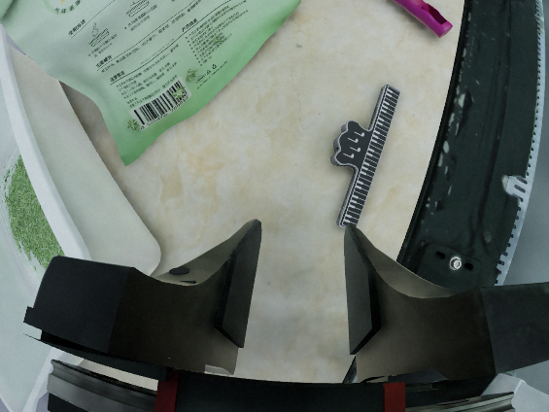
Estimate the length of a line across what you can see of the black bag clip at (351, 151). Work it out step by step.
Real span ≈ 4.6 cm
Endpoints: (333, 145), (379, 160)
Span in pixels = √((379 - 333)² + (160 - 145)²) = 48 px
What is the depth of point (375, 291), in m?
0.09
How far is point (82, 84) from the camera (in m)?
0.20
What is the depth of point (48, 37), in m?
0.13
